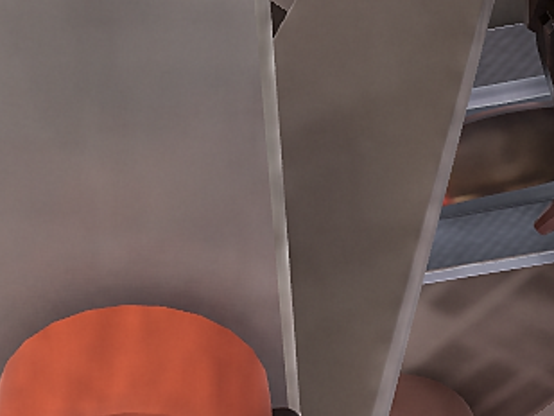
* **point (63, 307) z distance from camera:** 0.111 meters
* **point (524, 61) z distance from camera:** 0.338 meters
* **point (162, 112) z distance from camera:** 0.097 meters
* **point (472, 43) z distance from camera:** 0.283 meters
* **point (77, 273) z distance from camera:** 0.109 meters
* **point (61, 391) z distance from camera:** 0.097 meters
